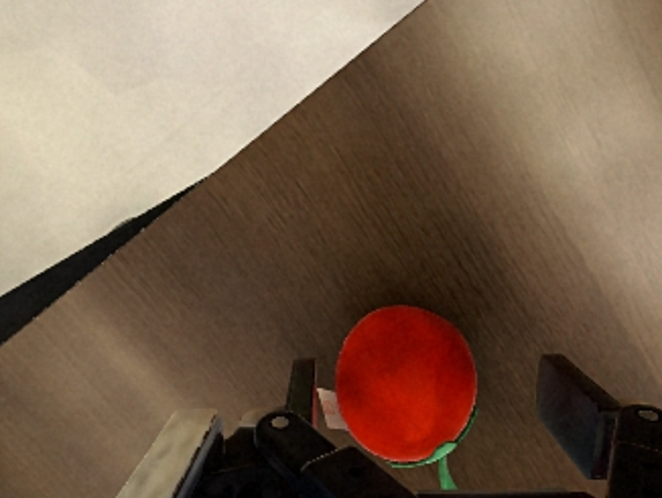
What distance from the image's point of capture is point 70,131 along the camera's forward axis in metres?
0.921

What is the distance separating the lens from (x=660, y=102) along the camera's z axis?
0.168m

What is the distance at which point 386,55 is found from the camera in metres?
0.173

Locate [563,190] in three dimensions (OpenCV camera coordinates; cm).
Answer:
(8.5, -2.0, 17.7)

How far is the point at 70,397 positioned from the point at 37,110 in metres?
0.874

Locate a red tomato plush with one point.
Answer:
[423, 379]

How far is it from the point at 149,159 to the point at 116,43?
0.196m

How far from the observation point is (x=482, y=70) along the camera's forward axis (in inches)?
6.74

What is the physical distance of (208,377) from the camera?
0.207 meters

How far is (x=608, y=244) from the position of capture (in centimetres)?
18.0

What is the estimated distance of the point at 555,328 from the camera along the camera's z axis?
0.618ft

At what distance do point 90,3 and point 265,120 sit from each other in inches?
13.69

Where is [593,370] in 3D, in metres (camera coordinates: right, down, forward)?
(0.106, 0.050, 0.191)

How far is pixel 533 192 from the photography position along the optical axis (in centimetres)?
17.8
